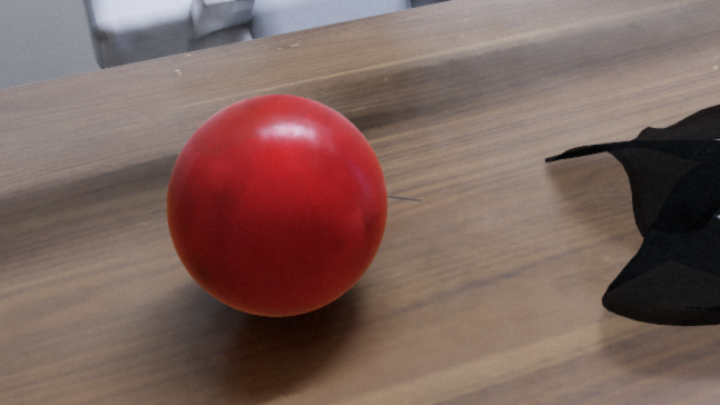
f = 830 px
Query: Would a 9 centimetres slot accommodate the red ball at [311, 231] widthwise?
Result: Yes
